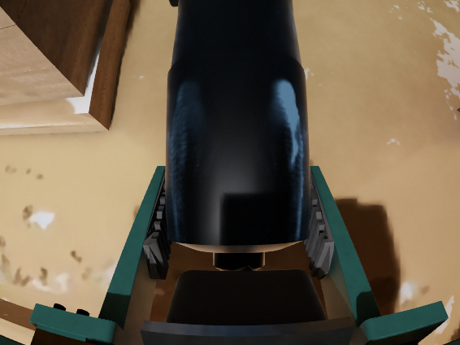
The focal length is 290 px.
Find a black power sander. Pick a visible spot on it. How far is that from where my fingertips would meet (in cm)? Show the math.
Where the fingertips would meet: pixel (238, 188), depth ~ 13.4 cm
Black power sander: pixel (242, 142), depth ~ 9.7 cm
Ahead = object depth - fingertip depth = 9.7 - 13.4 = -3.7 cm
Right of the fingertips ~ 0.1 cm
Down from the fingertips ~ -2.2 cm
Straight-line distance = sqrt(ahead**2 + right**2 + down**2) = sqrt((-3.7)**2 + 0.1**2 + (-2.2)**2) = 4.3 cm
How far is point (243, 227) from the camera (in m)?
0.093
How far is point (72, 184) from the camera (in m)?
0.183
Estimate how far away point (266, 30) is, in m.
0.110
